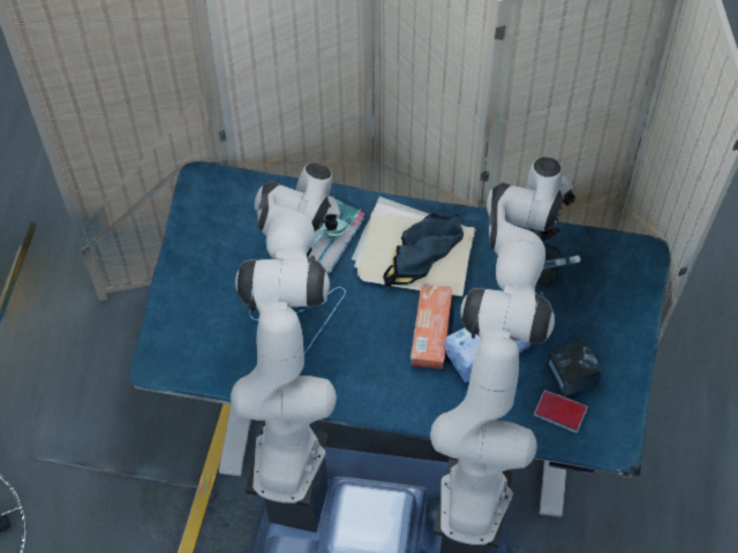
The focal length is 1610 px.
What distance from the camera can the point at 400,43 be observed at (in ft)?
14.516

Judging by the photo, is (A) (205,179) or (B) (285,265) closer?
(B) (285,265)

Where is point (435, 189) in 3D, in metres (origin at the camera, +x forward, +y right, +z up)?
(4.880, 0.201, 0.264)

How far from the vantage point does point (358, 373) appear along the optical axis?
4.353 metres

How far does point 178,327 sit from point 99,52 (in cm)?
80.1

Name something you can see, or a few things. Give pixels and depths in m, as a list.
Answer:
- orange box (431, 334): 4.347 m
- red flat case (551, 403): 4.295 m
- black box (577, 370): 4.256 m
- dark grey pouch (407, 263): 4.434 m

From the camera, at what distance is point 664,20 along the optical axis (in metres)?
4.138

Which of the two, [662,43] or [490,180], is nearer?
[662,43]

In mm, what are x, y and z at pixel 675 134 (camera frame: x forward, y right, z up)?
(4300, 819, 381)

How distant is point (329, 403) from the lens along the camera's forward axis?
3902mm

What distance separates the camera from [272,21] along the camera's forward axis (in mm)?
4237

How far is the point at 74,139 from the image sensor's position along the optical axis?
4423 mm

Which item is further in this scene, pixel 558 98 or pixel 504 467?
pixel 558 98

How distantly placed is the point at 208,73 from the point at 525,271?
1.094m

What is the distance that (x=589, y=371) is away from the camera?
13.956 ft

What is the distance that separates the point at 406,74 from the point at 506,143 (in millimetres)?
365

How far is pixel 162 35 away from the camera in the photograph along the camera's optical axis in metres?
4.090

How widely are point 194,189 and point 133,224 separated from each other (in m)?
0.366
